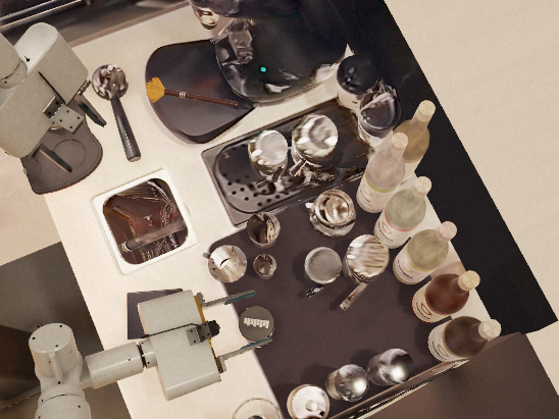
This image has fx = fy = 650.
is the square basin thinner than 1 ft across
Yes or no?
yes

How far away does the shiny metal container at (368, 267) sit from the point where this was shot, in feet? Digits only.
3.8

